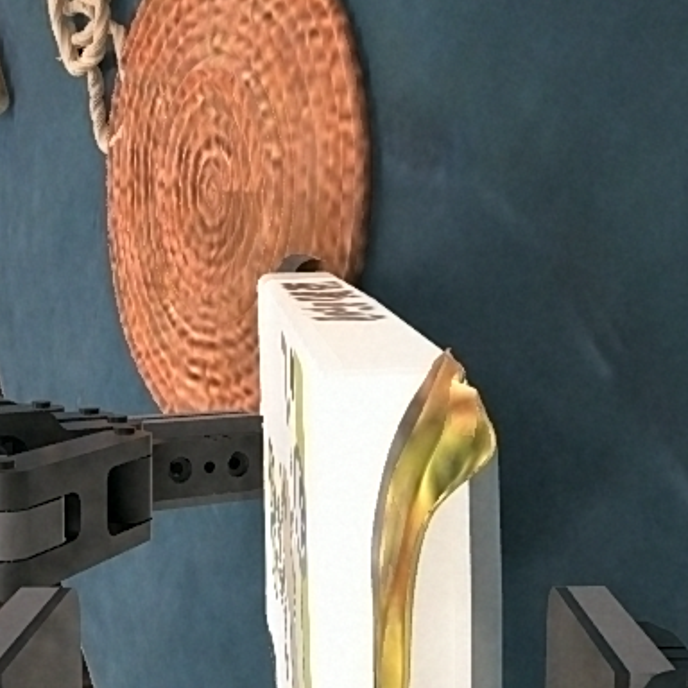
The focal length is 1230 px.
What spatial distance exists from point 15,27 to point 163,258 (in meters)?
0.179

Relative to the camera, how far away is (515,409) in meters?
0.272

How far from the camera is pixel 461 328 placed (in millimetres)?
286

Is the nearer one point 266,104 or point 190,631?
point 266,104

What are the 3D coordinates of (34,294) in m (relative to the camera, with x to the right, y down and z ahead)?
(-0.130, -0.021, 0.521)

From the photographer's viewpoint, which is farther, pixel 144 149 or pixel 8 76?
pixel 8 76

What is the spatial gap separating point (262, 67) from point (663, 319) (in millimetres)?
157

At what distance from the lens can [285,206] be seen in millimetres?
340

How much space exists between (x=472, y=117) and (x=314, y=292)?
0.189 ft

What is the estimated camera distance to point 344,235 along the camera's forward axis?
31.7 centimetres

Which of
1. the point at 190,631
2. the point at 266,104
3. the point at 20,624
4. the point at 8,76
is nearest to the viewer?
the point at 20,624

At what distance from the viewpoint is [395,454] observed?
16.5cm

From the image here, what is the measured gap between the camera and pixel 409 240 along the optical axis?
30.2cm

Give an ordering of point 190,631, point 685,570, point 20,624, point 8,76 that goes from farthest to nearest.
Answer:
point 8,76 > point 190,631 > point 685,570 > point 20,624

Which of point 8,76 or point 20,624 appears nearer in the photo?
point 20,624

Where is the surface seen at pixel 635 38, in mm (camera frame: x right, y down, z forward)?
(56, -58, 240)

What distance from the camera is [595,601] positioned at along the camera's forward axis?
15.2 centimetres

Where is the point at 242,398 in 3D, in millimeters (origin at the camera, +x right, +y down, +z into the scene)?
(-30, 16, 366)

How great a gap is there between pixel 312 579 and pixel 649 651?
0.070 m

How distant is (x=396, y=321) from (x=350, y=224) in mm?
111

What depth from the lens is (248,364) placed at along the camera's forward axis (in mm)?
361

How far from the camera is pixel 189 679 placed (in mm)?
413

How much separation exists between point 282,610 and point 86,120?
0.836ft
